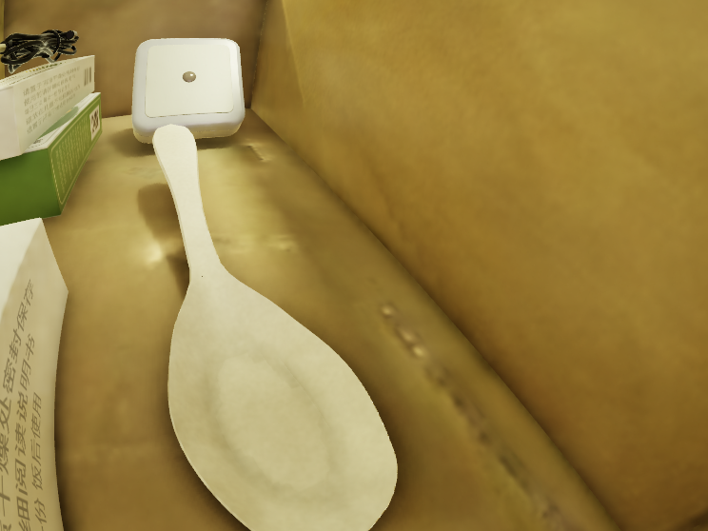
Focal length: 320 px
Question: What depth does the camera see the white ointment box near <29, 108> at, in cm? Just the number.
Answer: 6.1

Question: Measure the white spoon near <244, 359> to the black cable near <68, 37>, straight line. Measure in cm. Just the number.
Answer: 19.3

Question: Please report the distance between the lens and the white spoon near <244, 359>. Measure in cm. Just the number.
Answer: 6.4

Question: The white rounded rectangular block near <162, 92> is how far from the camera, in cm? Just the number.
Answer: 12.9

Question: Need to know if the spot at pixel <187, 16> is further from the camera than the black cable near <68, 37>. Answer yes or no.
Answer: yes

